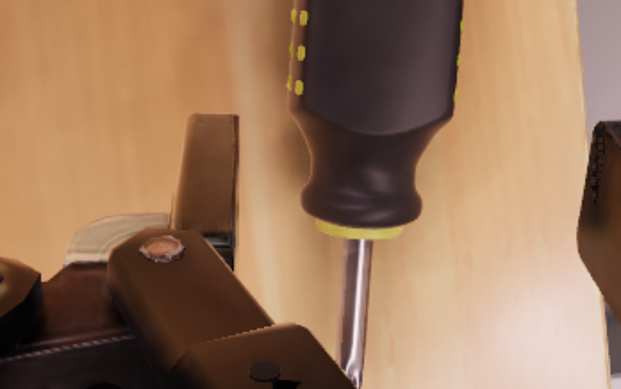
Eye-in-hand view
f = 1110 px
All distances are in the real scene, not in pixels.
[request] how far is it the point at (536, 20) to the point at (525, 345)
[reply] About 7 cm.
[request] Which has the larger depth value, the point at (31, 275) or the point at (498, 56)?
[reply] The point at (498, 56).
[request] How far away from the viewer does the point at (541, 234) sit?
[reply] About 24 cm.
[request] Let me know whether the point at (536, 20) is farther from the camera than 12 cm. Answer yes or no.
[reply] Yes.
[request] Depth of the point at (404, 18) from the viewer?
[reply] About 20 cm.
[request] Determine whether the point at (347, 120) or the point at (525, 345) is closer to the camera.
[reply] The point at (347, 120).
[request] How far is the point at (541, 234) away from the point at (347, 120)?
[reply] About 6 cm.
